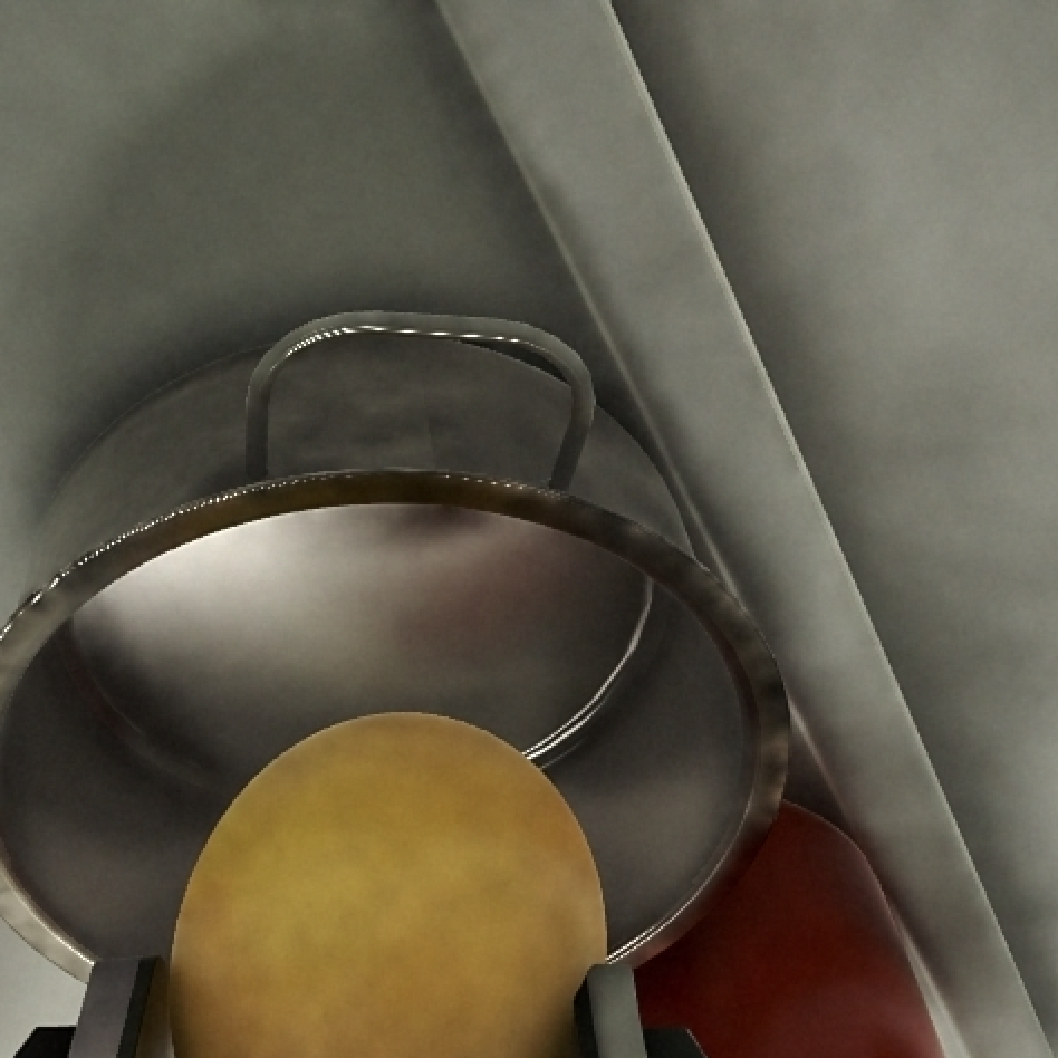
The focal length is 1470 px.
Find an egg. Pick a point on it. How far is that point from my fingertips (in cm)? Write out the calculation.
Where the fingertips would meet: pixel (366, 1008), depth ≈ 15.3 cm
Egg: pixel (416, 851), depth ≈ 13.6 cm
Forward = object depth - fingertip depth = 13.6 - 15.3 = -1.7 cm
Right of the fingertips ≈ 0.5 cm
Down from the fingertips ≈ -1.9 cm
Total distance = sqrt(forward^2 + right^2 + down^2) = sqrt((-1.7)^2 + 0.5^2 + (-1.9)^2) = 2.6 cm
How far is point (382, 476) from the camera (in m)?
0.141
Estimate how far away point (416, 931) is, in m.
0.131
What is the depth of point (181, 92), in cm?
15.4
